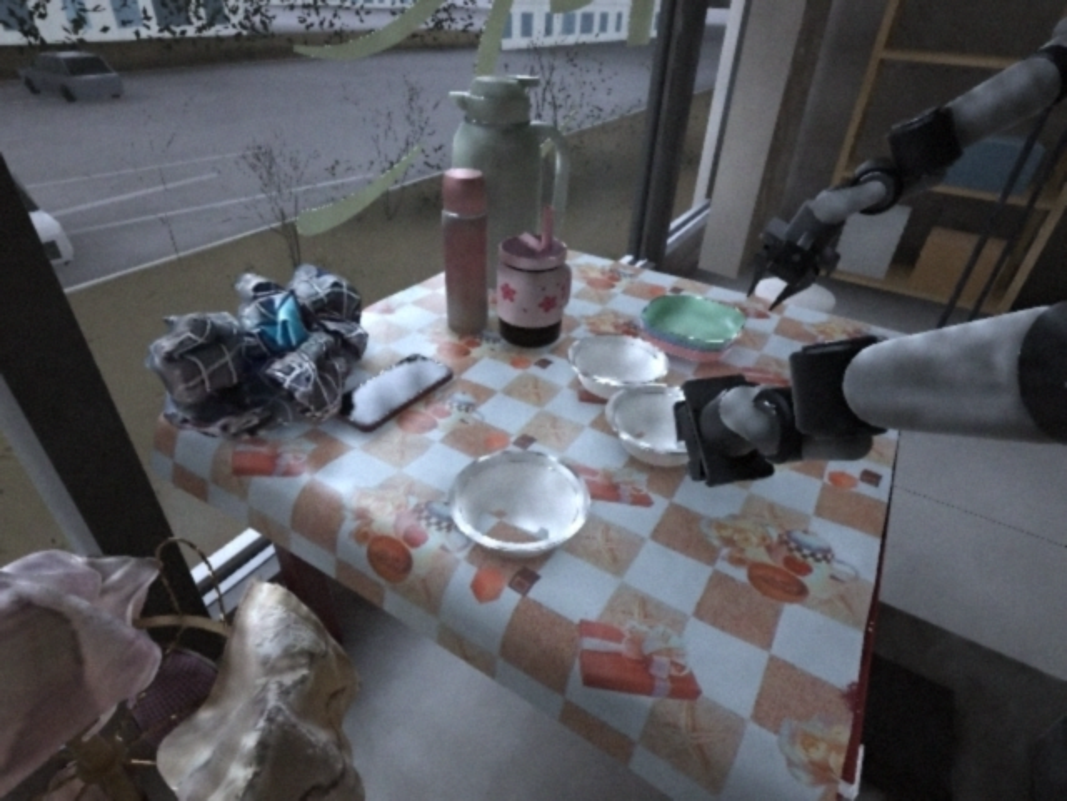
<question>Could you tell me whether the tall pink cylinder @ [474, 267] would fit into a gap 10 centimetres wide? Yes or no?</question>
<answer>yes</answer>
<question>When you look at this picture and think about how far things are from the camera, which would you say is nearer, the beige cloth @ [280, 756] or the white bowl @ [552, 488]?</question>
<answer>beige cloth</answer>
<question>Do you know how wide the white bowl @ [552, 488] is, in centimetres?</question>
<answer>13.3</answer>
<question>distance from camera to the tall pink cylinder @ [474, 267], in centimetres?</question>
<answer>85.8</answer>
